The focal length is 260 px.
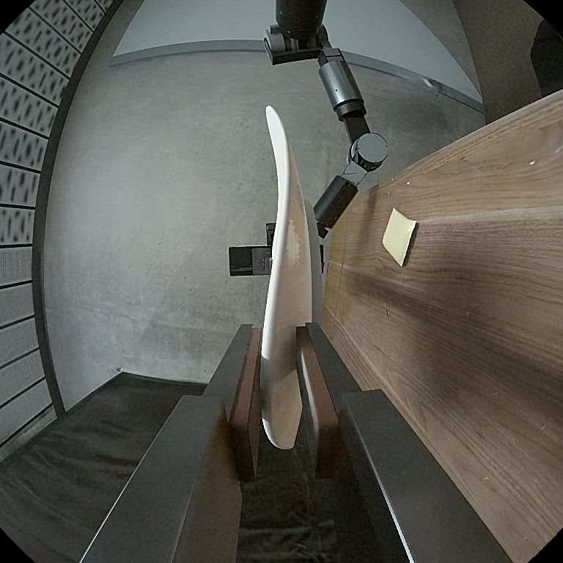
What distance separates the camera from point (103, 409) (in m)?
0.659

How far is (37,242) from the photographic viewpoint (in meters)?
0.959

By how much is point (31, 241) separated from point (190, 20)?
1.488 m

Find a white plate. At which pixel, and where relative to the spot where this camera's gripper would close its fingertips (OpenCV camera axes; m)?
(294,246), offset (0.004, -0.032, -0.002)

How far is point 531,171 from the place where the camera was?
0.141 metres

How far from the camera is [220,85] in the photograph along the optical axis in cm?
93.2

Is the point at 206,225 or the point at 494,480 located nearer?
the point at 494,480

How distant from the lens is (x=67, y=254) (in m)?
1.027

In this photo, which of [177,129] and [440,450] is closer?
[440,450]

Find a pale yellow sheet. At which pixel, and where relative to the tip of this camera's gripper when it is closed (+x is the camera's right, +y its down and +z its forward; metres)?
[398,243], offset (0.197, -0.085, 0.319)

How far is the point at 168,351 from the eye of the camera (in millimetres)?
1103

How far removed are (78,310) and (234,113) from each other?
1256 millimetres

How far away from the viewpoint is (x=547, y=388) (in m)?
0.112

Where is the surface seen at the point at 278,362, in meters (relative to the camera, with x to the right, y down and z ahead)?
(-0.001, 0.021, 0.063)

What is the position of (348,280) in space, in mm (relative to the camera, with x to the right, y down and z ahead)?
(196, -3, 736)

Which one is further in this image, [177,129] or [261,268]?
[177,129]

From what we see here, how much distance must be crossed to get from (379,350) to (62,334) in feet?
5.219

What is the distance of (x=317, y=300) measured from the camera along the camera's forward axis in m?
0.123

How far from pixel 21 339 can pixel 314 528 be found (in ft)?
5.154
